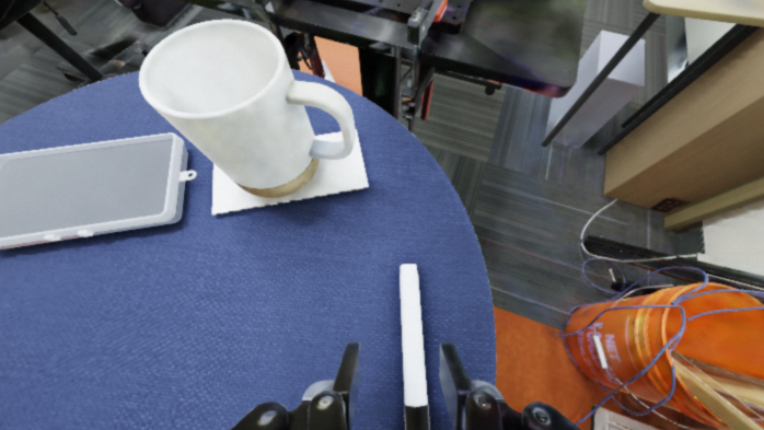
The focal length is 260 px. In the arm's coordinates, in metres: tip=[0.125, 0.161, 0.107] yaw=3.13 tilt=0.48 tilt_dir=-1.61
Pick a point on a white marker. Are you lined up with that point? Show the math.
White marker: pixel (413, 298)
Where the gripper would land: (395, 346)
Offset right in the image: about 0.014 m
Offset up in the image: about 0.038 m
Image right, in the arm's axes = (cos(yaw), sin(yaw)) = (cos(3.13), sin(3.13)) = (-1.000, 0.012)
Image up, in the arm's axes = (-sin(yaw), cos(yaw)) = (-0.012, -1.000)
Move = offset right * image right + offset up * image up = 0.014 * (-1.000, 0.012) + 0.038 * (-0.012, -1.000) = (-0.014, -0.038) m
Goal = tip + move = (0.125, 0.161) + (-0.014, -0.038) = (0.111, 0.123) m
Length of the move = sqrt((-0.014)^2 + (-0.038)^2) = 0.040 m
Lined up (within 0.02 m)? 0.040 >= 0.02, so no
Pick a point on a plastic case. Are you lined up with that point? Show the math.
Plastic case: pixel (70, 197)
Where the gripper would land: (395, 346)
Offset right in the image: about -0.296 m
Offset up in the image: about 0.125 m
Image right, in the arm's axes = (cos(yaw), sin(yaw)) = (cos(3.13), sin(3.13)) = (-1.000, 0.012)
Image up, in the arm's axes = (-sin(yaw), cos(yaw)) = (-0.012, -1.000)
Move = offset right * image right + offset up * image up = -0.296 * (-1.000, 0.012) + 0.125 * (-0.012, -1.000) = (0.294, -0.129) m
Goal = tip + move = (0.125, 0.161) + (0.294, -0.129) = (0.419, 0.032) m
Length of the move = sqrt(0.294^2 + (-0.129)^2) = 0.321 m
Lined up (within 0.02 m)? 0.321 >= 0.02, so no
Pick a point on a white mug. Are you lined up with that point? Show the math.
White mug: pixel (262, 135)
Where the gripper would land: (395, 346)
Offset right in the image: about -0.092 m
Offset up in the image: about 0.135 m
Image right, in the arm's axes = (cos(yaw), sin(yaw)) = (cos(3.13), sin(3.13)) = (-1.000, 0.012)
Image up, in the arm's axes = (-sin(yaw), cos(yaw)) = (-0.012, -1.000)
Move = offset right * image right + offset up * image up = -0.092 * (-1.000, 0.012) + 0.135 * (-0.012, -1.000) = (0.090, -0.136) m
Goal = tip + move = (0.125, 0.161) + (0.090, -0.136) = (0.215, 0.025) m
Length of the move = sqrt(0.090^2 + (-0.136)^2) = 0.163 m
Lined up (within 0.02 m)? 0.163 >= 0.02, so no
